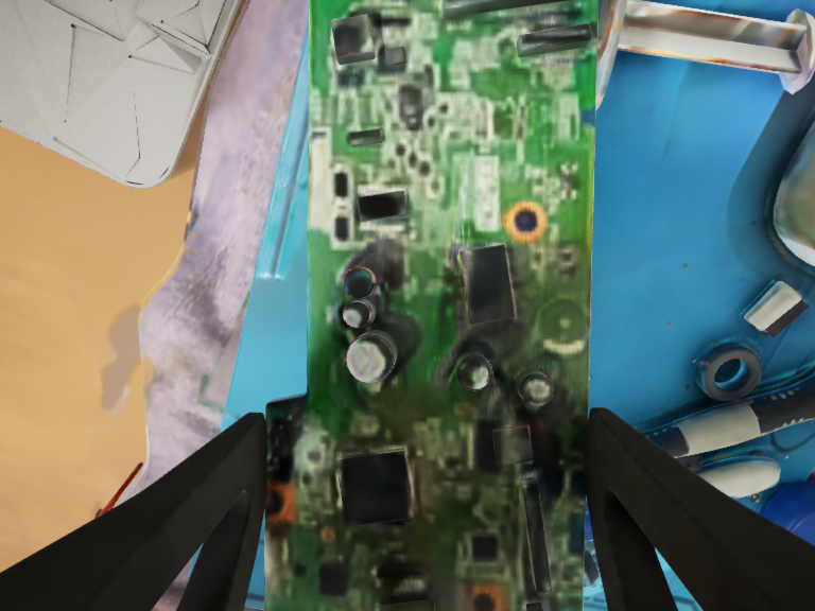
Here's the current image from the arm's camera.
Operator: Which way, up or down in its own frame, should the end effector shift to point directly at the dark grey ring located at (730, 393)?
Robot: down
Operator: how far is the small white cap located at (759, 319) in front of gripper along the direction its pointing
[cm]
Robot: 8.8 cm
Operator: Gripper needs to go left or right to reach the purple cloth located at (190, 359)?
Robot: left
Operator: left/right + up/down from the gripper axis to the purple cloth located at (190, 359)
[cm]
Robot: left 8.3 cm, down 4.3 cm
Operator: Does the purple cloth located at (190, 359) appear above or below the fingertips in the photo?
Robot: above
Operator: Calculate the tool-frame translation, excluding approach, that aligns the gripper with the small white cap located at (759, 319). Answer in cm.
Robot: right 11.5 cm, down 2.7 cm
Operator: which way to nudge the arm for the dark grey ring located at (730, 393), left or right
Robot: right
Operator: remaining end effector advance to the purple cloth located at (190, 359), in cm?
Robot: 8.0 cm
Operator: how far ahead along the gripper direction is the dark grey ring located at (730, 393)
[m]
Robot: 0.084 m
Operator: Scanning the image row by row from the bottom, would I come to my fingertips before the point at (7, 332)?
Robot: yes
